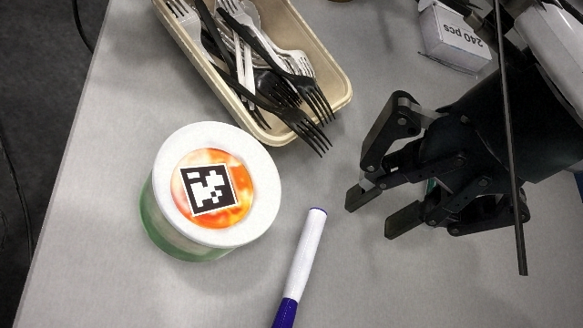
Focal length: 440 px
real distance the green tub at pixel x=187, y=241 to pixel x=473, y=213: 22.4 centimetres
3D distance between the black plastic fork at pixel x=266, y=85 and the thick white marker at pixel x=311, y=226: 15.6 centimetres
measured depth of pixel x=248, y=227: 33.3 centimetres
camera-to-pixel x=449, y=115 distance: 28.1 centimetres
